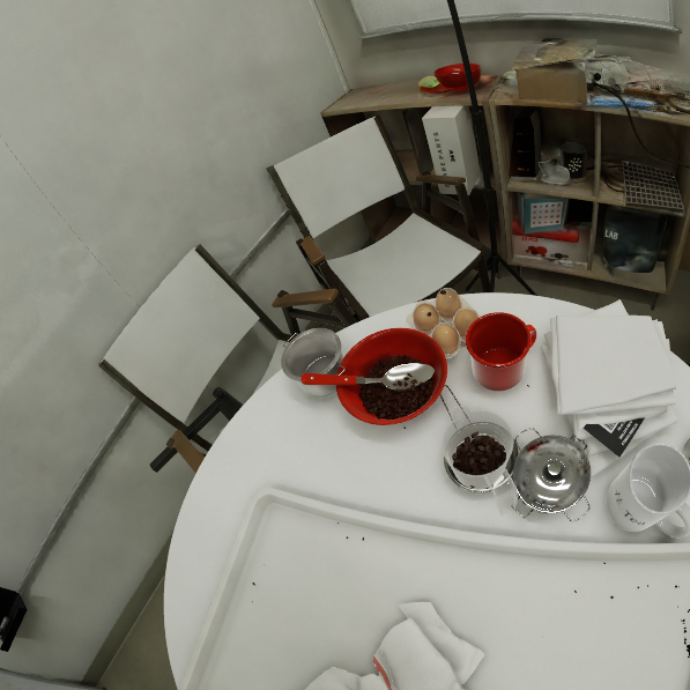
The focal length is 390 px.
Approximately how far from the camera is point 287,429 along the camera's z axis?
0.620 metres

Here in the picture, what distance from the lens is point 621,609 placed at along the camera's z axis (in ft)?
0.985

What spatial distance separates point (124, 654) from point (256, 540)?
1318 mm

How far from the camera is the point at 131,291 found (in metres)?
0.963

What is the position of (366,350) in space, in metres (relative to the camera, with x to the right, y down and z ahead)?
(0.034, 0.009, 0.613)

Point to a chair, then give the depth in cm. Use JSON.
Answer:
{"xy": [360, 178], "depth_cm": 134.6}

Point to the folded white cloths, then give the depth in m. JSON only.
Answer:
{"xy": [590, 366], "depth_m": 0.440}

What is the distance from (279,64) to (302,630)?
1.584 metres

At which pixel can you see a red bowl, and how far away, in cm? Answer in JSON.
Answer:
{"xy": [368, 348], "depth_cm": 61.3}

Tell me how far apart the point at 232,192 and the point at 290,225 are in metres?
0.316

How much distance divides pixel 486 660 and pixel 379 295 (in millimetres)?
1016

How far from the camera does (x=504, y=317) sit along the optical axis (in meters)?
0.522

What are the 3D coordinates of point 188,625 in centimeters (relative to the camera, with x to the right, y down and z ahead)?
(-23.1, 42.3, 45.0)

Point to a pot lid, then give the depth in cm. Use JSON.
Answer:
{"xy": [539, 469], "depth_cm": 40.3}

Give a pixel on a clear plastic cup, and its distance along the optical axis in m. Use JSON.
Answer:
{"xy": [465, 427], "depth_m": 0.469}

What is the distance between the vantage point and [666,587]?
289mm

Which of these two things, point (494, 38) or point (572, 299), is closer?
point (494, 38)

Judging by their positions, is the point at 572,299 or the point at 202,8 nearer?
the point at 202,8

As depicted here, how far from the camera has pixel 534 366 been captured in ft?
1.775

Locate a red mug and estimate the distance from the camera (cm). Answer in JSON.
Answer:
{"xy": [505, 358], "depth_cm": 56.2}

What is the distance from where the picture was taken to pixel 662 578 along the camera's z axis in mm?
298

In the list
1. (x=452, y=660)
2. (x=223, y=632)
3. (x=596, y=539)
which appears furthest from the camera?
(x=223, y=632)

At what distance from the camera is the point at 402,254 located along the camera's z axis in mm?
1339
